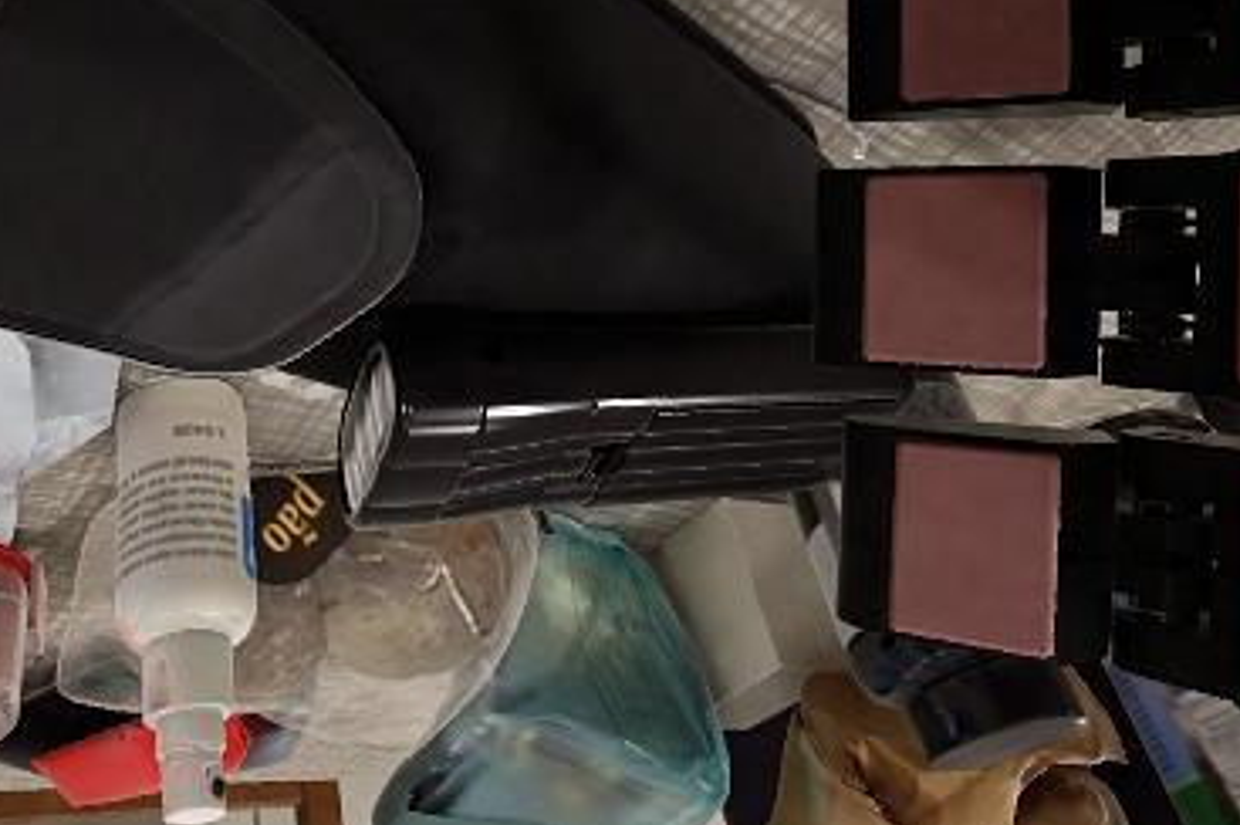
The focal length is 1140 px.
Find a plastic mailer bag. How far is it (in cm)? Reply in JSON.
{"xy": [38, 410], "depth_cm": 31.1}
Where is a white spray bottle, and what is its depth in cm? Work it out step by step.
Pixel: (170, 532)
Endpoints: (185, 379), (185, 628)
Size in the image = 628 − 379 = 249 px
Actual size ≈ 7.0 cm
Depth = focal length × actual size ÷ size in the image = 1140 × 7.0 ÷ 249 = 32.0 cm
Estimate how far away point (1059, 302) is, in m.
0.14
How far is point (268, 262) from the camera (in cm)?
17.0
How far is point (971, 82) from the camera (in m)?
0.14
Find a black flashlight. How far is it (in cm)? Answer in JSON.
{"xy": [424, 424], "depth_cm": 18.5}
